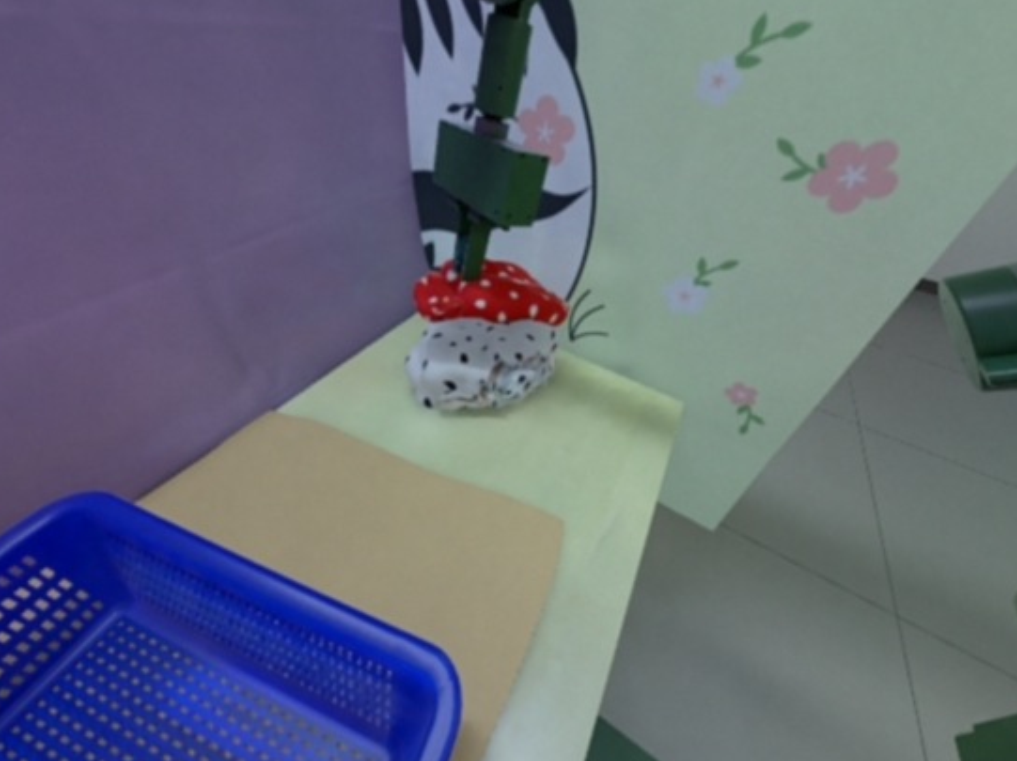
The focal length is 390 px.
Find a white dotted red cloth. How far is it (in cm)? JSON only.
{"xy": [506, 299], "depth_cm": 46.0}
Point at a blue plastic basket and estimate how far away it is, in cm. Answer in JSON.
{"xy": [245, 639], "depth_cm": 29.7}
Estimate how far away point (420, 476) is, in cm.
46.3
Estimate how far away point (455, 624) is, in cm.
35.1
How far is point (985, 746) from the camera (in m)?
0.139
